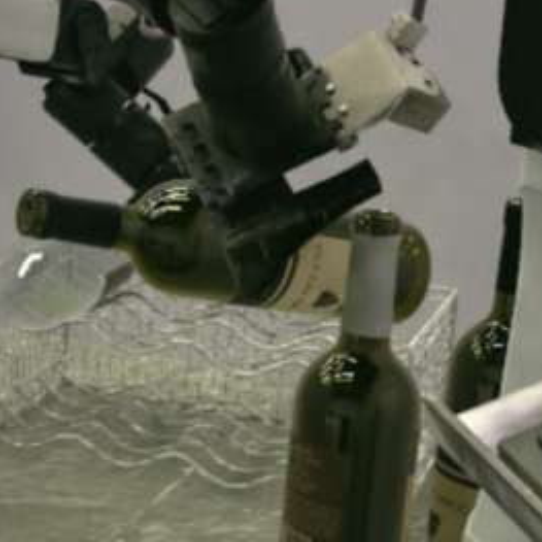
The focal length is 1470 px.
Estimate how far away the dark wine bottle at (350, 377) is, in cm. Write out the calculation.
Actual size ≈ 6.6 cm
Edge pixels: (303, 373), (418, 384)
Size in the image = √((418 - 303)² + (384 - 373)²) = 116 px
Distance = focal length · actual size / size in the image = 1470 · 6.6 / 116 = 83.6 cm
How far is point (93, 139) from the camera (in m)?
1.237
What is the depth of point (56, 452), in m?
1.241
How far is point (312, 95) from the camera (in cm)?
89.4
